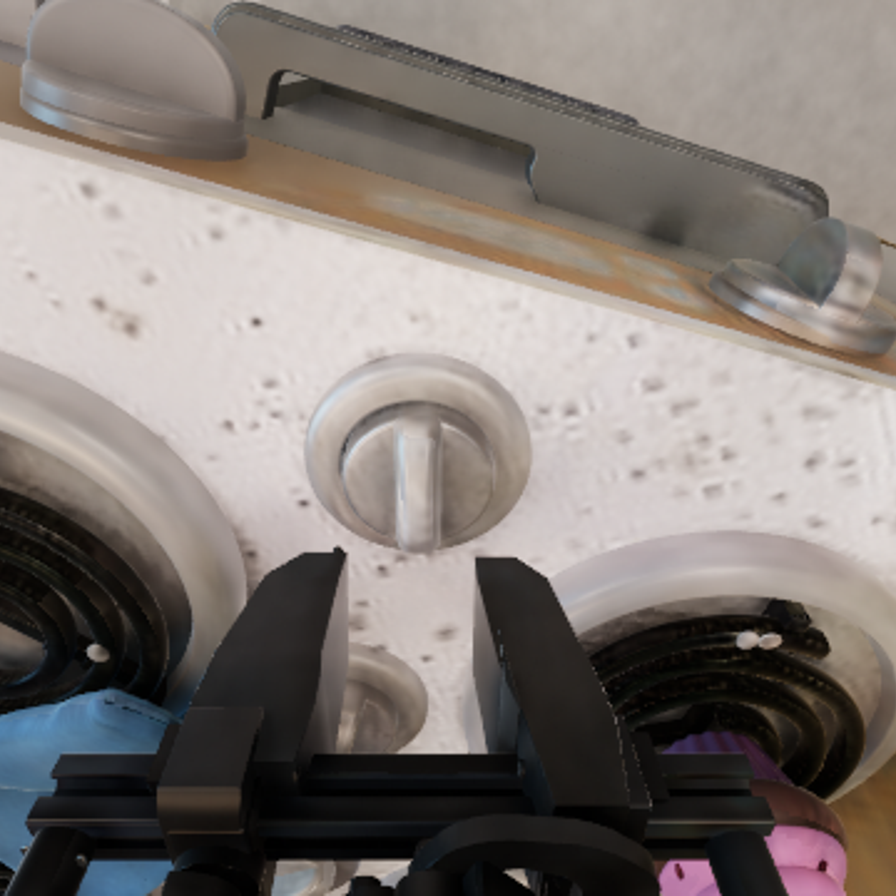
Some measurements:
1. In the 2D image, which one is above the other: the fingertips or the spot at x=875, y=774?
The fingertips
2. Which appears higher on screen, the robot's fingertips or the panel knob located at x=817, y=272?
The panel knob located at x=817, y=272
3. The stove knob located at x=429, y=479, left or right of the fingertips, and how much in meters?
Right 0.004 meters
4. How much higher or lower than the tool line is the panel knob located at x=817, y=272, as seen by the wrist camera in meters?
Up 0.039 meters
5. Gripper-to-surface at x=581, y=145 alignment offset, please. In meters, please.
Right 0.059 meters, up 0.064 meters
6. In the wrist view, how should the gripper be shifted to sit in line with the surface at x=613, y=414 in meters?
Right 0.046 meters, up 0.020 meters
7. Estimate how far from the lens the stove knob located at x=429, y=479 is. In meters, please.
0.137 meters
